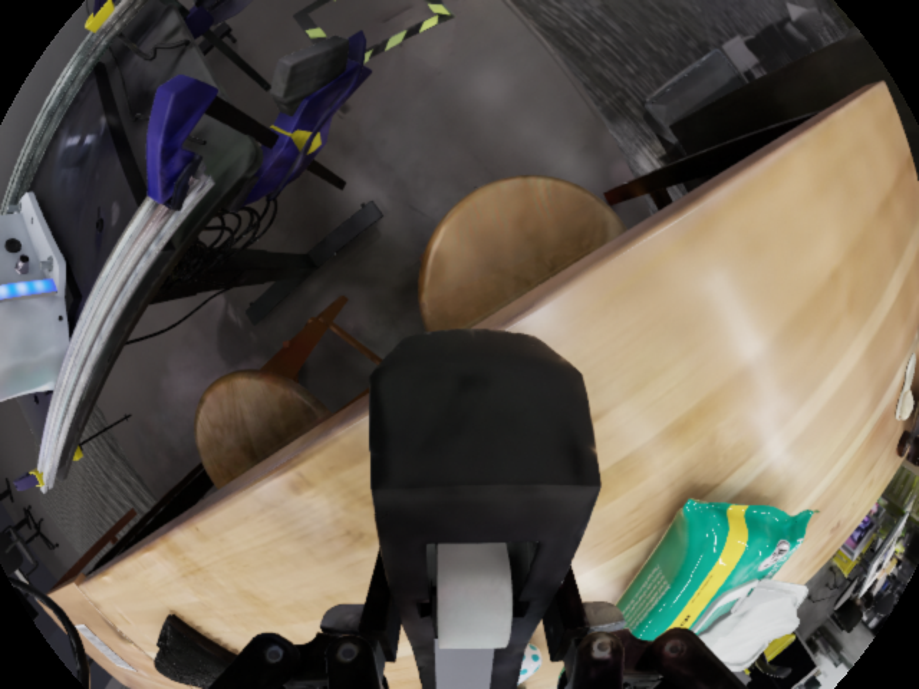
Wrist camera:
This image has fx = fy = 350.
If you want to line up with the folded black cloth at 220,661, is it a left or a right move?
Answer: The folded black cloth at 220,661? left.
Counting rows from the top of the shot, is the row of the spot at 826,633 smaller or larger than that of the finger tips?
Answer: The row number is larger for the spot at 826,633.
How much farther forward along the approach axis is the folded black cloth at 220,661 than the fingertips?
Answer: About 3.2 centimeters along the axis.
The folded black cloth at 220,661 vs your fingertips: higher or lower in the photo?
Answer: The folded black cloth at 220,661 is lower in the photo.
